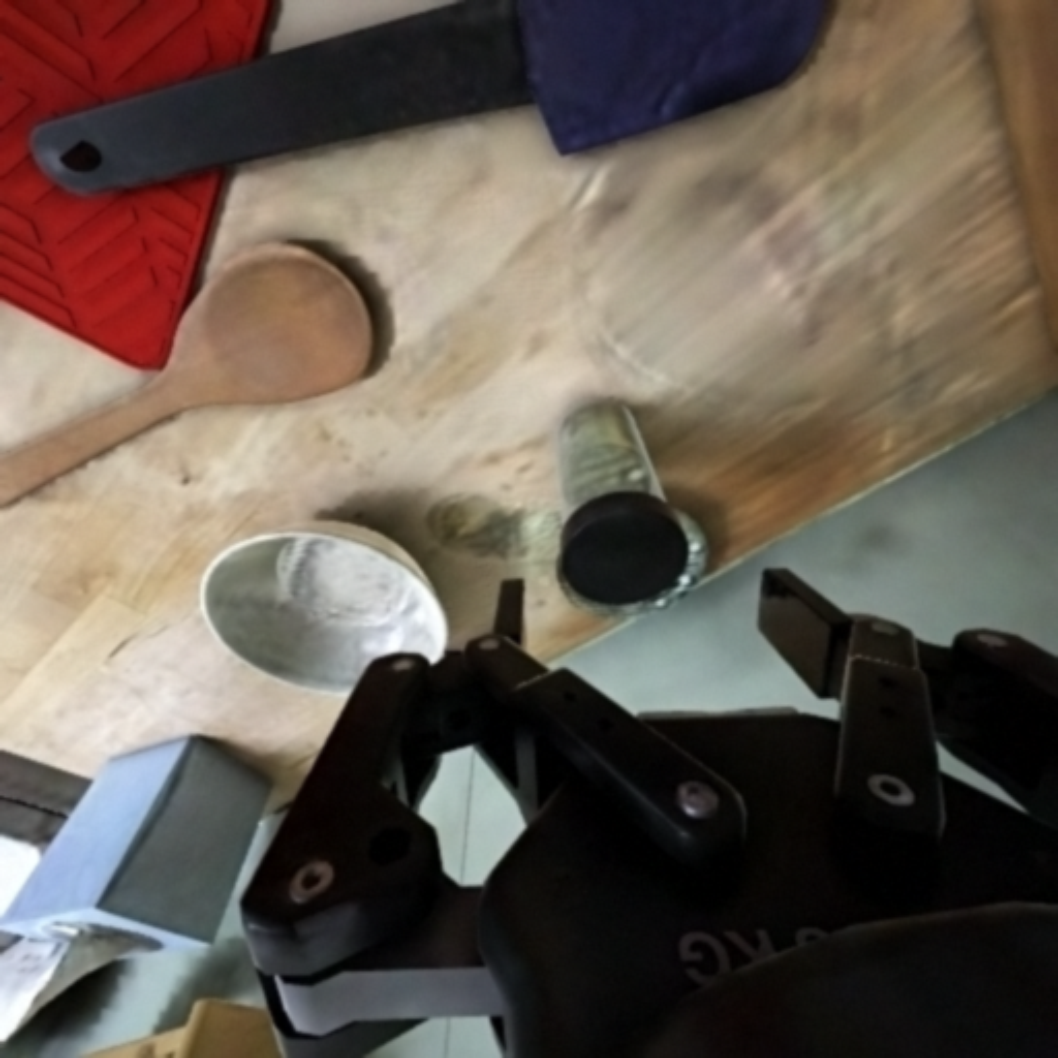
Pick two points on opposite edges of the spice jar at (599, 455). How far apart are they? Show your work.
Actual size ≈ 4.3 cm
Endpoints: (556, 466), (644, 444)
Apparent size = √((644 − 556)² + (466 − 444)²) = 91 px
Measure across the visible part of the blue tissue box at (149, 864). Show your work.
Actual size ≈ 16.4 cm
Endpoints: (70, 815), (225, 911)
Apparent size = √((225 − 70)² + (911 − 815)²) = 182 px
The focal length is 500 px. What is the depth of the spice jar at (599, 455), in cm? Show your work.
Distance from the camera = focal length × actual size ÷ apparent size = 500 × 4.3 ÷ 91 = 23.6 cm
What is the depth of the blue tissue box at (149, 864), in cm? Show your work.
Distance from the camera = focal length × actual size ÷ apparent size = 500 × 16.4 ÷ 182 = 45.1 cm
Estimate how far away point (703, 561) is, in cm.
31.5
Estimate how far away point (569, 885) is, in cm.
6.3
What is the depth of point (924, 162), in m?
0.209
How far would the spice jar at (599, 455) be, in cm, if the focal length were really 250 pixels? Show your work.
Distance from the camera = focal length × actual size ÷ apparent size = 250 × 4.3 ÷ 91 = 11.8 cm
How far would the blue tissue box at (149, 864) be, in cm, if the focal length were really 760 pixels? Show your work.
Distance from the camera = focal length × actual size ÷ apparent size = 760 × 16.4 ÷ 182 = 68.5 cm
